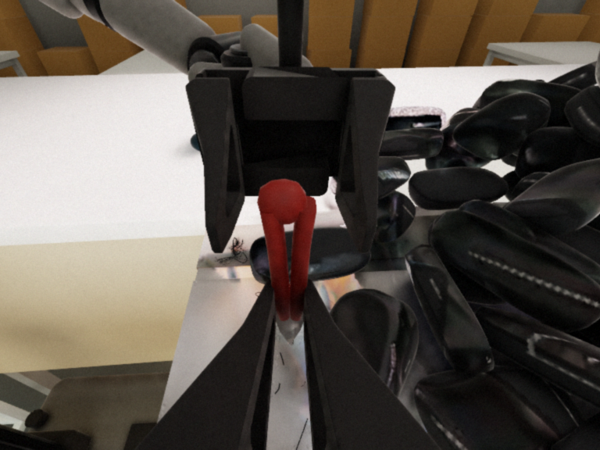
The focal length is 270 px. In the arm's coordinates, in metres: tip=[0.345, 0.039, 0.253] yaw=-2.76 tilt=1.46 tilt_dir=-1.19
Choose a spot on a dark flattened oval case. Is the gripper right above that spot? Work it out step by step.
Dark flattened oval case: pixel (584, 200)
Spot straight below the gripper: (291, 405)
Gap right in the picture: about 0.268 m
Gap up in the picture: about 0.125 m
Picture right, in the arm's axes = (cos(yaw), sin(yaw)) = (cos(-2.76), sin(-2.76)) = (-0.928, -0.372)
Picture up, in the arm's axes = (-sin(yaw), cos(yaw)) = (0.372, -0.928)
Move = gap right * picture right + gap up * picture up = 0.268 * (-0.928, -0.372) + 0.125 * (0.372, -0.928) = (-0.202, -0.216) m
New position = tip + move = (0.345, 0.039) + (-0.202, -0.216) = (0.143, -0.177) m
Distance to move = sqrt((-0.202)^2 + (-0.216)^2) = 0.296 m
Lined up (within 0.02 m)? 0.296 >= 0.02, so no
